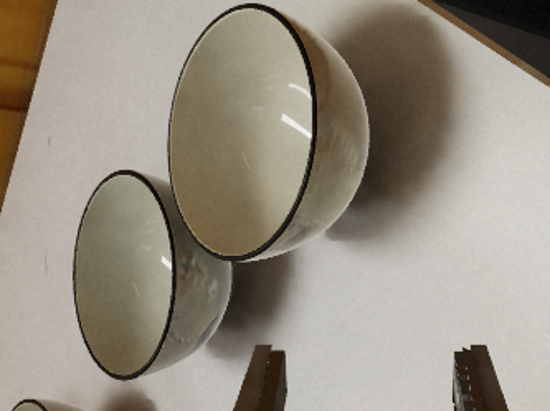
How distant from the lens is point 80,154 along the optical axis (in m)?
0.656

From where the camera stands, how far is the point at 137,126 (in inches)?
23.21

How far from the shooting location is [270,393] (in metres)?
0.169

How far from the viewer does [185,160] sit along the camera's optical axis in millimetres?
434

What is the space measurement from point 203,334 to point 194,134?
0.104 metres

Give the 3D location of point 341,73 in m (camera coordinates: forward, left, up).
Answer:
(0.364, -0.028, 0.056)

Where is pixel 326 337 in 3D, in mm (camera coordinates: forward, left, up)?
(427, -26, -67)

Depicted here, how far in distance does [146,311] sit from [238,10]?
0.677 ft

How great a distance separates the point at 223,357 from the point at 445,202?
7.40 inches

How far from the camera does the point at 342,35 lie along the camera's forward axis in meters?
0.430

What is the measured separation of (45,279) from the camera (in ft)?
2.284

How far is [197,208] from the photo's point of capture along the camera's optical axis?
425mm

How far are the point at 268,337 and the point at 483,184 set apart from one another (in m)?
0.165

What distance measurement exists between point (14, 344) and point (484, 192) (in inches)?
20.08

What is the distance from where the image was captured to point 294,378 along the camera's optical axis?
0.445m

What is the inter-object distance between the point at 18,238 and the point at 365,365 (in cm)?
42.6

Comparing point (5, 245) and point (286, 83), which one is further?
point (5, 245)

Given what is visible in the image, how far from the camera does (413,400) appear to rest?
377 millimetres

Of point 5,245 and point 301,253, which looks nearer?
point 301,253

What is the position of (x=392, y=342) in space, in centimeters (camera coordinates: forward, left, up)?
(39.0, -5.4, -6.4)
